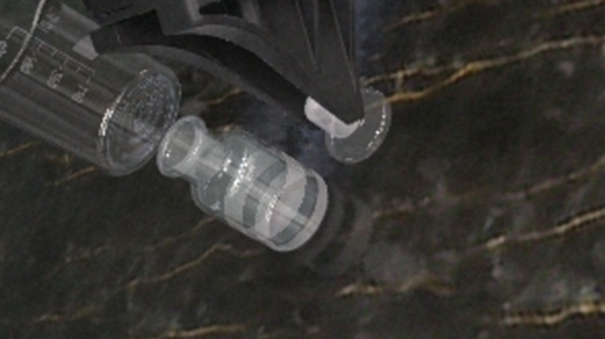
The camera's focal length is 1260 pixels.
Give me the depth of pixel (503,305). approx. 514 mm
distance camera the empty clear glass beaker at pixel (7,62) approx. 761 mm
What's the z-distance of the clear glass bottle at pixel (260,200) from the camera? approx. 592 mm
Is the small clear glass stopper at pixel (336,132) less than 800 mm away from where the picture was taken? yes
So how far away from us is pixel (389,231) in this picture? approx. 581 mm
